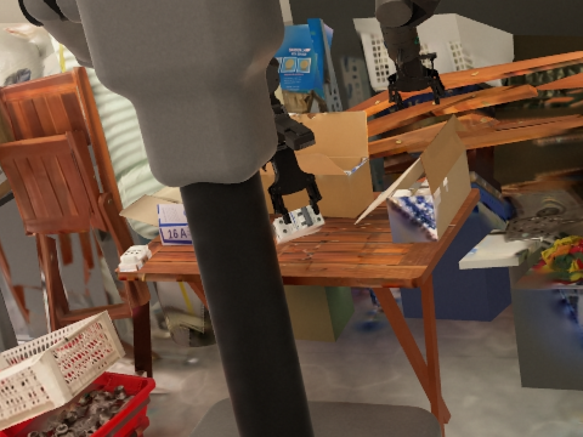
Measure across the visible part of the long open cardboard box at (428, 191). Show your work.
Physical span ~ 12.6 cm
Edge pixels: (406, 171), (455, 215)
Apparent span = sqrt((455 - 406)**2 + (215 - 171)**2) = 66 px
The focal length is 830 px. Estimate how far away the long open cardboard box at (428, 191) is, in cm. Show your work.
Depth = focal length * physical span / apparent span = 830 * 12.6 / 66 = 158.5 cm
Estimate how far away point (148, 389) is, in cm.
208.5
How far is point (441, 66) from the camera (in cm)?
206.1
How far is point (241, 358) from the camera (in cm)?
134.5
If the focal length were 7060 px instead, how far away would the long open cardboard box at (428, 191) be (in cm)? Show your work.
Depth = focal length * physical span / apparent span = 7060 * 12.6 / 66 = 1347.8 cm
